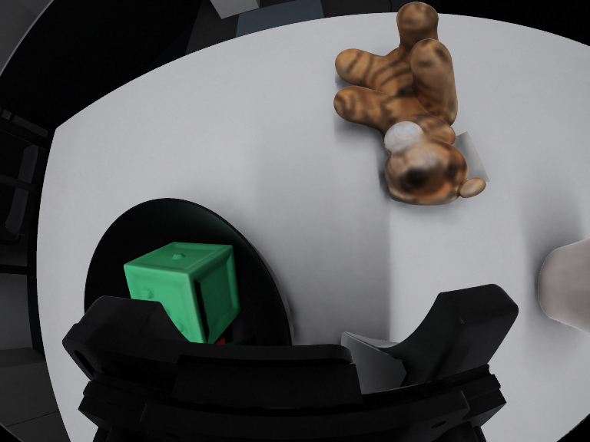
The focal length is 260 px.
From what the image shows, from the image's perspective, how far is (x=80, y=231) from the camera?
10.18 inches

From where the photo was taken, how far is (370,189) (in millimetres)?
190

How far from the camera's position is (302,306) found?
187 mm

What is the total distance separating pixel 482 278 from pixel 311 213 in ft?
0.467

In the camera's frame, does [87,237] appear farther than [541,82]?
Yes

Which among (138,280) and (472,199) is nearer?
(138,280)

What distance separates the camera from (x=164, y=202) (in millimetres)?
152

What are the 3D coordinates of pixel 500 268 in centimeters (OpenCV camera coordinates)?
(15.8, 3.7, 15.7)

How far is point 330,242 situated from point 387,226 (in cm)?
4.3

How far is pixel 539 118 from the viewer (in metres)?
0.163

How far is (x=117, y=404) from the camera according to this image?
32mm

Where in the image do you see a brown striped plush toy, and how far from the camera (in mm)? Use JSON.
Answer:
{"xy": [419, 135], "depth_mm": 138}

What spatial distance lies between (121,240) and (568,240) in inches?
14.83

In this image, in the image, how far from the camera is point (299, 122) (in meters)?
0.213

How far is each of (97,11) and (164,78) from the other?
57.75 inches

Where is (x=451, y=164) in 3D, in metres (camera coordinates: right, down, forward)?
(0.092, -0.033, 0.133)

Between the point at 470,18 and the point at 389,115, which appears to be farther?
the point at 470,18

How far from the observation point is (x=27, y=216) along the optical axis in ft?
2.581
